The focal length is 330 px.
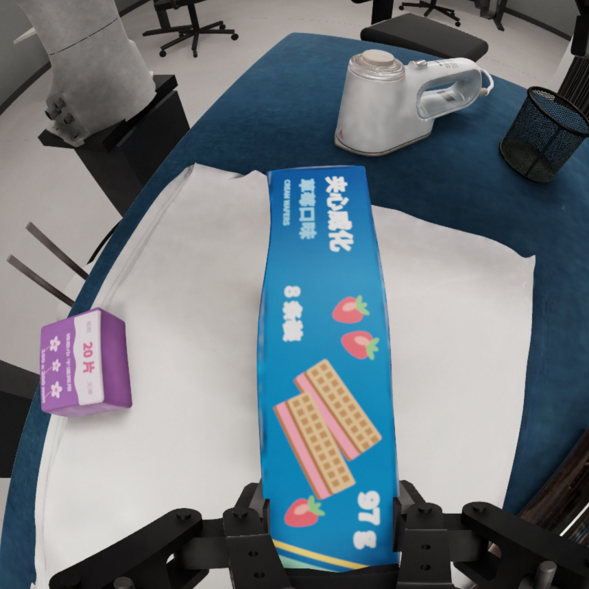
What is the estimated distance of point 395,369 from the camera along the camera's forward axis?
0.22 metres

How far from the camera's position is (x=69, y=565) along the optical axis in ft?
0.53

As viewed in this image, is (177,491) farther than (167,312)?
No

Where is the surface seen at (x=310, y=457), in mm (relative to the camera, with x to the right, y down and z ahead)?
(6, 60, 111)

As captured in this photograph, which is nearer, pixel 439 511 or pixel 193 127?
pixel 439 511

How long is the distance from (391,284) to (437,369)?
75 mm

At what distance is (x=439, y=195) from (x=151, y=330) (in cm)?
30.1

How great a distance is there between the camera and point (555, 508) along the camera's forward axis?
135mm

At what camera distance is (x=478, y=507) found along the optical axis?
0.08 metres

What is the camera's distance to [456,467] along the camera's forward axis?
194 mm

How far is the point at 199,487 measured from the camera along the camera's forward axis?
20.2cm

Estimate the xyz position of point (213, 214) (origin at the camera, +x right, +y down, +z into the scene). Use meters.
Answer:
(-0.075, -0.073, 0.290)

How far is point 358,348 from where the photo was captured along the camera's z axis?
0.13m

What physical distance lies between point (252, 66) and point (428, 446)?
555 mm

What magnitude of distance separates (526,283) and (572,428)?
0.463 feet

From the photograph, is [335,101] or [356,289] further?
[335,101]

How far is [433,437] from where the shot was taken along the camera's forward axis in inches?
8.07

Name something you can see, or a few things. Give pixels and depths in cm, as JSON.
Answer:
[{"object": "purple package", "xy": [94, 370], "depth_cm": 20.1}, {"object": "blue box", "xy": [323, 225], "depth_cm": 14.9}, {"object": "dark brown bottle", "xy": [580, 511], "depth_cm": 12.1}, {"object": "white handheld steamer", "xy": [386, 99], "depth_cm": 26.7}, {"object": "black mesh pen holder", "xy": [531, 167], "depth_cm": 29.2}]
